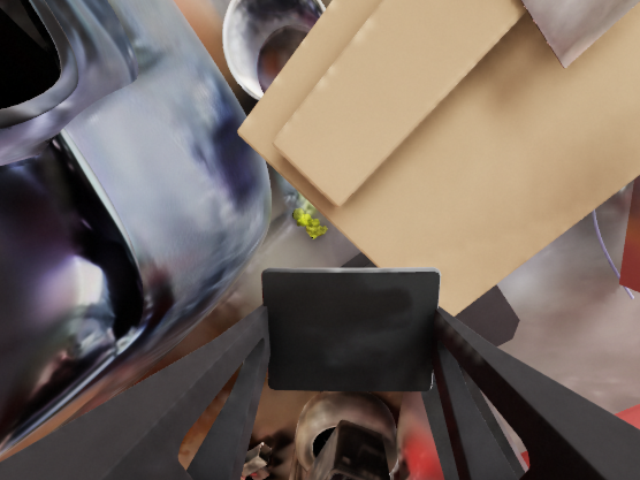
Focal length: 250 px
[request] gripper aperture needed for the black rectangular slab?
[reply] approx. 0.068 m
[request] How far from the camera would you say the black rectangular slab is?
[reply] approx. 0.106 m
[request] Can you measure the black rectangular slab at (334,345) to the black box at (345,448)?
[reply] approx. 1.312 m
